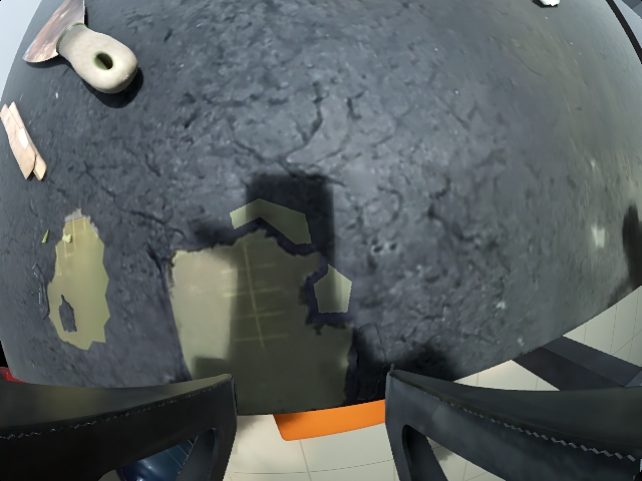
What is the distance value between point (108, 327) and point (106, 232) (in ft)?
0.160

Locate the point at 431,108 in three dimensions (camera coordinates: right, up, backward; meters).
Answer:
(0.051, 0.061, -0.110)

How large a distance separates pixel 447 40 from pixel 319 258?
5.28 inches

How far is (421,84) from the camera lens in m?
0.110

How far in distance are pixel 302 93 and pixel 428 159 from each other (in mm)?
62

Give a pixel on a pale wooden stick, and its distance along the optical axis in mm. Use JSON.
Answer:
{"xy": [26, 151], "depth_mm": 102}

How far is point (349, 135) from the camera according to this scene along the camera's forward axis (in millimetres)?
110

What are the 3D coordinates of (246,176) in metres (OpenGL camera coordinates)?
(-0.031, 0.026, -0.109)

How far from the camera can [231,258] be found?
10.9 centimetres

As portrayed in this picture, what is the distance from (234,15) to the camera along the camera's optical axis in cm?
10.9

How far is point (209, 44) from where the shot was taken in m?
0.108

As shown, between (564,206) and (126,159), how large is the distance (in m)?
0.233

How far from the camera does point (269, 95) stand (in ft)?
0.358

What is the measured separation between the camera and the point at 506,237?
0.111m

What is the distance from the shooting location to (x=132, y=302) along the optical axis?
0.357ft

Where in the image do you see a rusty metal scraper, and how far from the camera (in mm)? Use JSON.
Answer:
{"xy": [80, 45], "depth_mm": 85}
